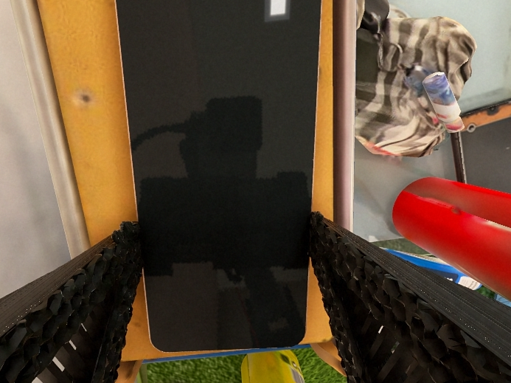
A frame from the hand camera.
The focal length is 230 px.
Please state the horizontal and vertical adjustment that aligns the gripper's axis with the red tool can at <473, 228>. right by 16.7 cm; down by 3.8 cm
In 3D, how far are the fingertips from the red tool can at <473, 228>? 17.4 cm
